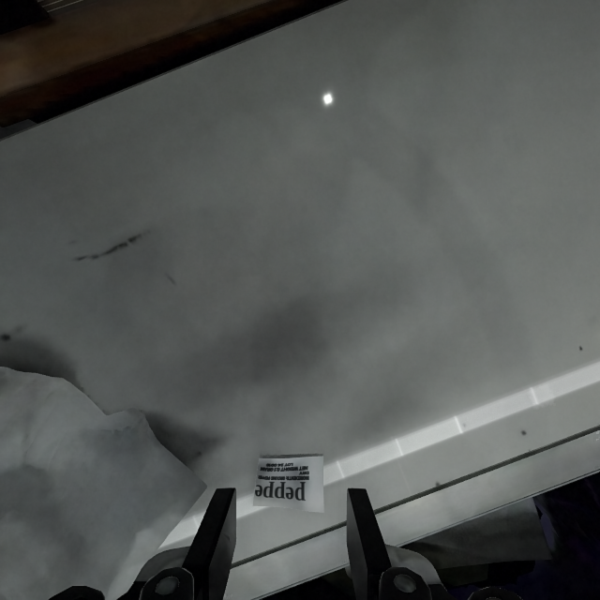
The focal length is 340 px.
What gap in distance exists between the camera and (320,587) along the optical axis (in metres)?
0.46

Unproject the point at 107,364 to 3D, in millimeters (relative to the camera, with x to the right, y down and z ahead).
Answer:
(-81, 27, 142)

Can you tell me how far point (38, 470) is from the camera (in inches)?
5.60

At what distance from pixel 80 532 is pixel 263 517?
0.07m

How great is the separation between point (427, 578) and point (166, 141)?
0.17m

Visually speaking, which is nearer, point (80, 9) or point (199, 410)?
point (199, 410)

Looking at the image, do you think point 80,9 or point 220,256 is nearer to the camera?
point 220,256

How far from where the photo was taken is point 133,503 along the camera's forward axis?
0.13m

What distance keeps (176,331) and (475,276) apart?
127 mm

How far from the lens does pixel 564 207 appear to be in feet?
0.46

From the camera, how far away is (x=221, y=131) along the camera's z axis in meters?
0.14

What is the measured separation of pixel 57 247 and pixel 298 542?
0.526 ft

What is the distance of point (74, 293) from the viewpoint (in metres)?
0.14

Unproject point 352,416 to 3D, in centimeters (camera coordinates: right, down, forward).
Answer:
(2.2, 4.9, 14.2)

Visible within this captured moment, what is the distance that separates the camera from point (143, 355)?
5.58 inches

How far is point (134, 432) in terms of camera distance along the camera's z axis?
0.14 meters

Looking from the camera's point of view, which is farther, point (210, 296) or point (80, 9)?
point (80, 9)

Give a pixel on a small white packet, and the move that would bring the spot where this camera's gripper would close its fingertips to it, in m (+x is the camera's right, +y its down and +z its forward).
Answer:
[278,478], offset (-0.006, -0.005, 0.015)
